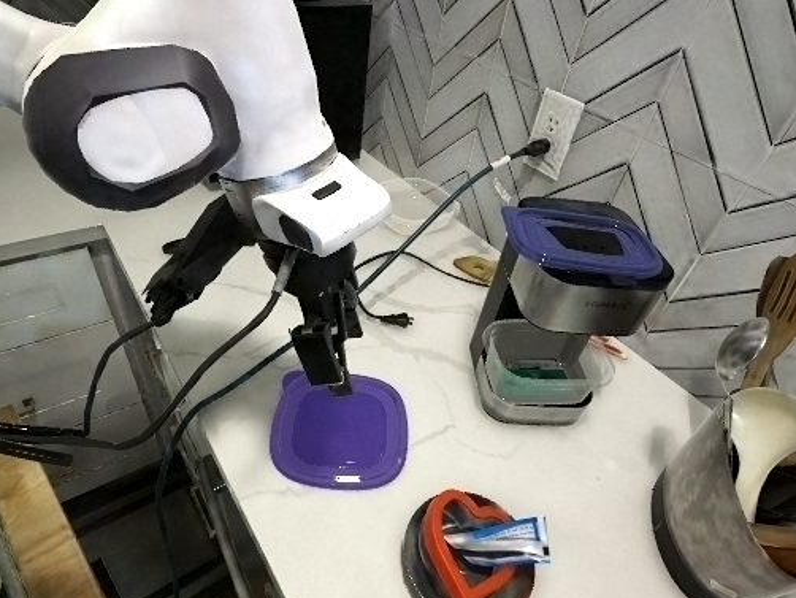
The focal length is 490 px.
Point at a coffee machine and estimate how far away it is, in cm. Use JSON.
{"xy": [554, 308], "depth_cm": 51.3}
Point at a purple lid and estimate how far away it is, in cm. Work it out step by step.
Pixel: (325, 433)
Opposite edges: (271, 426), (407, 437)
Apparent span = √((407 - 271)² + (437 - 426)²) = 136 px
True span ≈ 16.9 cm
Distance = focal length × true span / apparent span = 490 × 16.9 / 136 = 60.9 cm
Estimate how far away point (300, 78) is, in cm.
30.3
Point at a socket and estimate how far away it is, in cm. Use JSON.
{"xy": [568, 115], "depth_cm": 74.6}
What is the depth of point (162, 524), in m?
0.72
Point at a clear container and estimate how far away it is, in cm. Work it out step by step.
Pixel: (590, 365)
Opposite edges: (485, 361), (613, 361)
Apparent span = 613 - 485 = 128 px
True span ≈ 15.5 cm
Distance = focal length × true span / apparent span = 490 × 15.5 / 128 = 59.3 cm
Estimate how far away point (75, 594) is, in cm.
62.4
